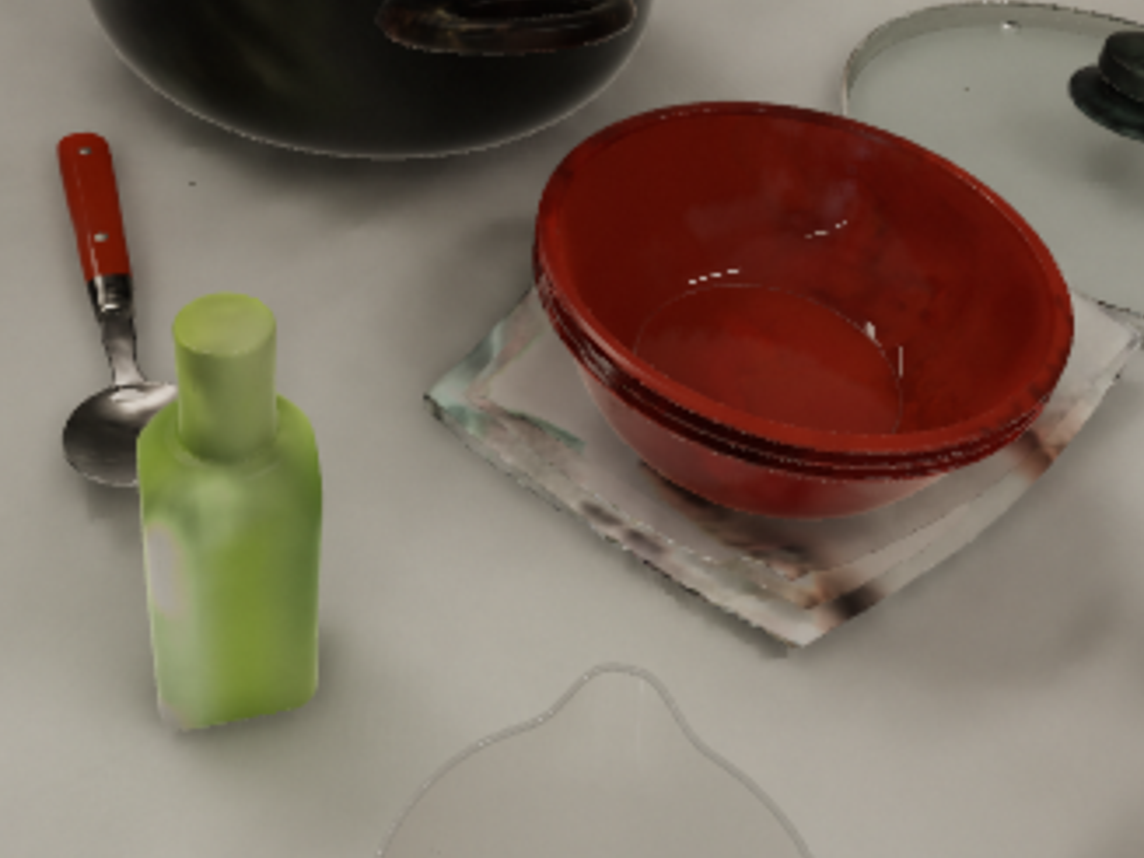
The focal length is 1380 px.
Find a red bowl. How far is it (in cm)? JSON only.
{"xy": [865, 306], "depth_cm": 47.4}
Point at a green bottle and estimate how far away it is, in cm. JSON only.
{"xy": [243, 590], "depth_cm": 31.3}
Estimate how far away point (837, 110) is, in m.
0.61
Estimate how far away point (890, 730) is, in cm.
36.8
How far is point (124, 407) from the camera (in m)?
0.42
